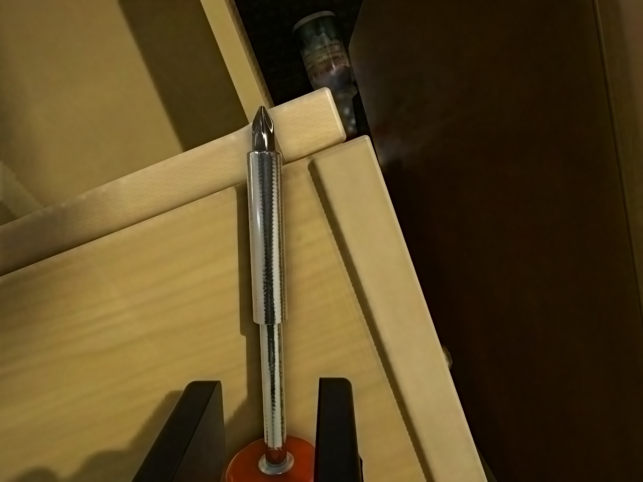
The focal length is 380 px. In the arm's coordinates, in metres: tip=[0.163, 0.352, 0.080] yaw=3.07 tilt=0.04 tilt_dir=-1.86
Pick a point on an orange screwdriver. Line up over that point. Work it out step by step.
Orange screwdriver: at (283, 464)
Going straight down, the gripper lands at: (282, 365)
Gap right in the image: about 0.000 m
Gap up in the image: about -0.030 m
Image right, in the arm's axes = (cos(yaw), sin(yaw)) = (cos(3.07), sin(3.07)) = (-0.997, 0.072)
Image up, in the arm's axes = (-sin(yaw), cos(yaw)) = (-0.072, -0.997)
Move = gap right * image right + gap up * image up = 0.000 * (-0.997, 0.072) + (-0.030) * (-0.072, -0.997) = (0.002, 0.030) m
Target = tip + move = (0.163, 0.352) + (0.002, 0.030) = (0.165, 0.382) m
Distance to move = sqrt(0.002^2 + 0.030^2) = 0.030 m
Already lined up (within 0.02 m)? 0.030 >= 0.02, so no
